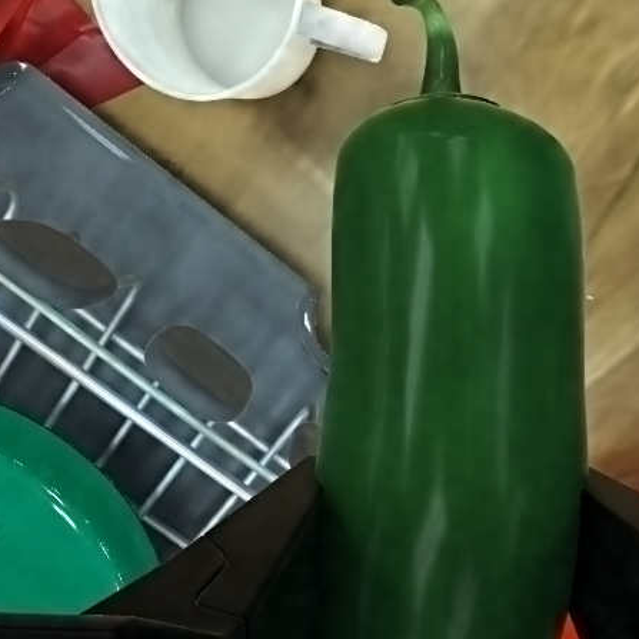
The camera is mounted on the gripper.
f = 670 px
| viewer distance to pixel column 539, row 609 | 84 millimetres |
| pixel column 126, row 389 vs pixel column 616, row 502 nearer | pixel column 616, row 502 |
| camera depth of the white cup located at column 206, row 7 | 306 millimetres |
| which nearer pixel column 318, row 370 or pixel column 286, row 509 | pixel column 286, row 509 |
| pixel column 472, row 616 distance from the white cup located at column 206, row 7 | 292 millimetres |
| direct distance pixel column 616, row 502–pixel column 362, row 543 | 33 millimetres |
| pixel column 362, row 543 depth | 83 millimetres |
